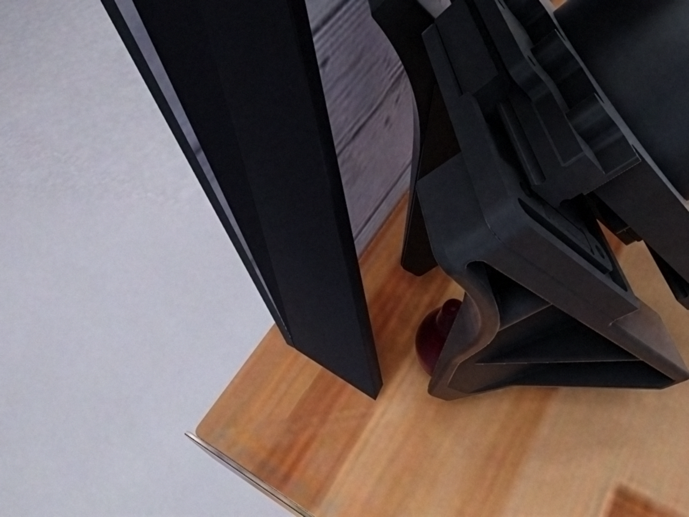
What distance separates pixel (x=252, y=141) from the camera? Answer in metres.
0.14 meters

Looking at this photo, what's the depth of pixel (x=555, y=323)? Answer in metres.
0.15 meters

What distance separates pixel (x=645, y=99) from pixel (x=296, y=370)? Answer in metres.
0.17 meters

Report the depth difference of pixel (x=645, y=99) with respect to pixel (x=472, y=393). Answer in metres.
-0.08 meters

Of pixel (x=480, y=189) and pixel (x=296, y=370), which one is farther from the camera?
pixel (x=296, y=370)

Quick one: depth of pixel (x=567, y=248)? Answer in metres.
0.10 meters

